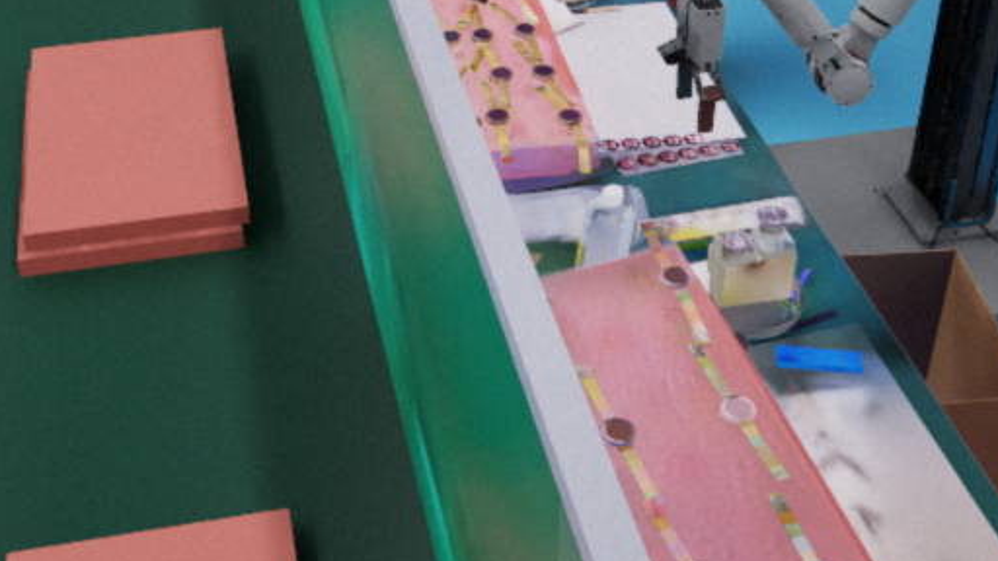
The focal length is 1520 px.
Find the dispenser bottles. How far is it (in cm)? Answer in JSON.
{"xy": [755, 267], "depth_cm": 204.9}
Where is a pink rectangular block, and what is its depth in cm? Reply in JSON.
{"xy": [535, 143], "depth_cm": 231.0}
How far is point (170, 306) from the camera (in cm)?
210.9
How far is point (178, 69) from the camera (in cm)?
251.1
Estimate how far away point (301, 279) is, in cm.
215.3
